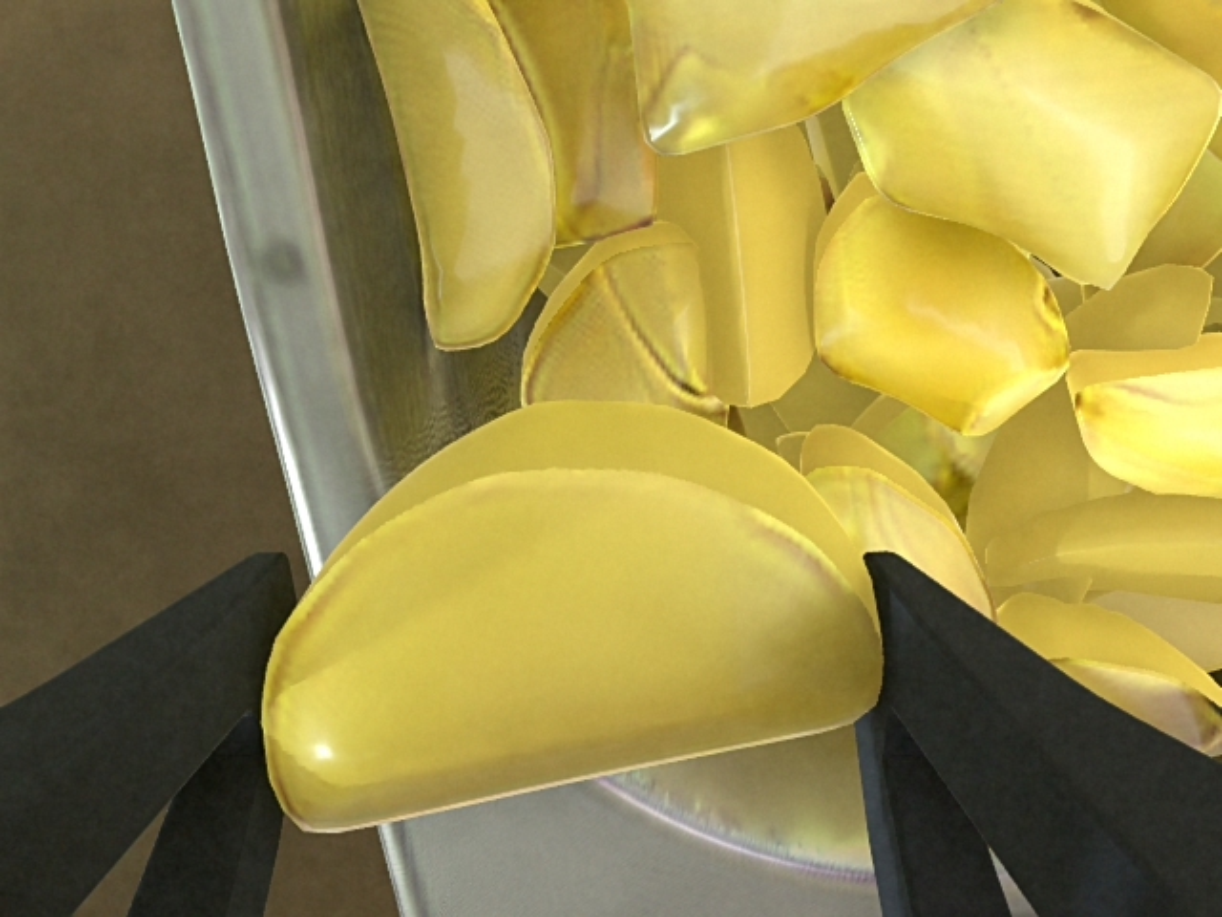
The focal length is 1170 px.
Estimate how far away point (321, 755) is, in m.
0.093
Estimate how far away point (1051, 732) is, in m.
0.068
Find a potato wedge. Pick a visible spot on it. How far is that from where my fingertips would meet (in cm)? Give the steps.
Where the fingertips would meet: at (576, 606), depth ≈ 10.9 cm
Potato wedge: at (707, 616), depth ≈ 9.1 cm
Forward = object depth - fingertip depth = 9.1 - 10.9 = -1.8 cm
Right of the fingertips ≈ 1.1 cm
Down from the fingertips ≈ -0.1 cm
Distance = sqrt(forward^2 + right^2 + down^2) = sqrt((-1.8)^2 + 1.1^2 + (-0.1)^2) = 2.1 cm
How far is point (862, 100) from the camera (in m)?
0.146
